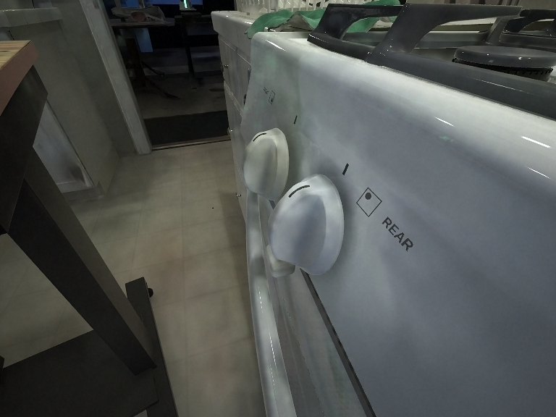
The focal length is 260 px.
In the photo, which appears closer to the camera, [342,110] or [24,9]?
[342,110]

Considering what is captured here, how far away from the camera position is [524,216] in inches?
2.38

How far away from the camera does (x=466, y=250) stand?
0.074m

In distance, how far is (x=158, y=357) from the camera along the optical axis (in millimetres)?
788

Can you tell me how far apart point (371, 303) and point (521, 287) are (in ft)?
0.176

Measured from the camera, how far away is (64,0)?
1.418 metres

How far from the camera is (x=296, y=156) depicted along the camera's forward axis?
0.178m

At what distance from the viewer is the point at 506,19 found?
0.810 ft

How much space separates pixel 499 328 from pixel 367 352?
55 mm

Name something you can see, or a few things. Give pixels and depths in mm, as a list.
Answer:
- stove grate (401, 34): 146 mm
- stove knob (318, 218): 125 mm
- burner cap (487, 55): 182 mm

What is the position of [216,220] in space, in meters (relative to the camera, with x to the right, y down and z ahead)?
(-0.340, 0.066, 1.419)

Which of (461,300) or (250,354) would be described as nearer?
(461,300)

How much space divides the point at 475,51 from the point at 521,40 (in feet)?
0.415

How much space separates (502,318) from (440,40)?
313mm

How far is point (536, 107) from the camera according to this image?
8.1 cm

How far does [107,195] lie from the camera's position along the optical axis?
1612 millimetres

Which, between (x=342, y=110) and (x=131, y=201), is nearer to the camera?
(x=342, y=110)

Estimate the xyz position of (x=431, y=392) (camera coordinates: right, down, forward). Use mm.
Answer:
(49, 59, 82)
